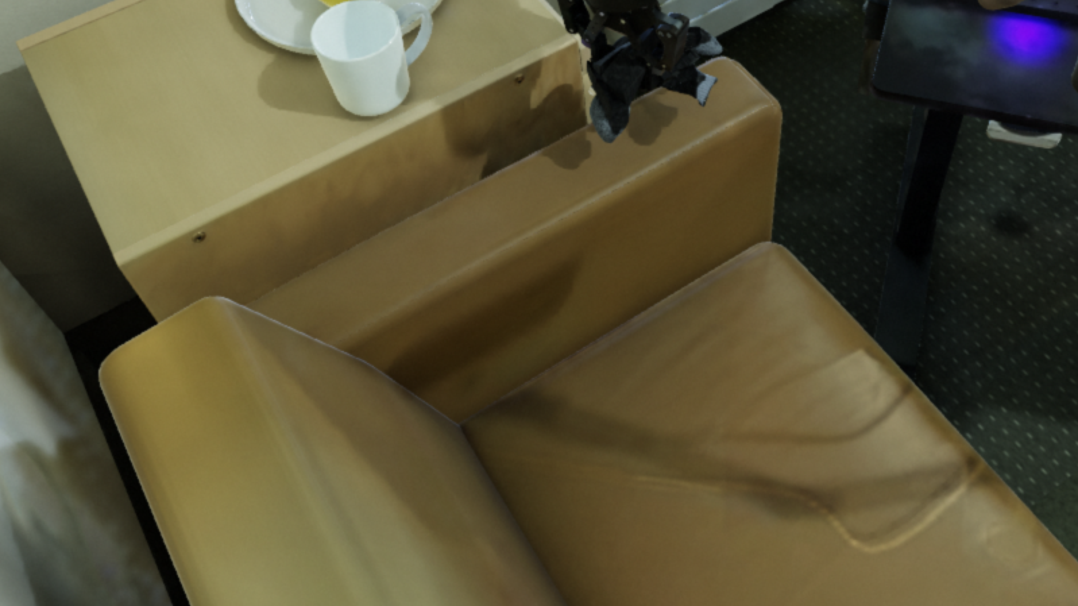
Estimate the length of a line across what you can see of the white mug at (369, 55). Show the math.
Real span ≈ 12.4 cm
Edges: (366, 116), (373, 0)
Apparent span = √((373 − 366)² + (116 − 0)²) = 116 px
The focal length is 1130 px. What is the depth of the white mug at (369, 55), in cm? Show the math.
Distance = focal length × real span ÷ apparent span = 1130 × 12.4 ÷ 116 = 120.8 cm
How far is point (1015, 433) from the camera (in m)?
1.743
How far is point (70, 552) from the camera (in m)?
1.197
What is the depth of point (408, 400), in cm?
117.6
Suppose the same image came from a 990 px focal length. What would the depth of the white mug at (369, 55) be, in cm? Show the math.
Distance = focal length × real span ÷ apparent span = 990 × 12.4 ÷ 116 = 105.8 cm
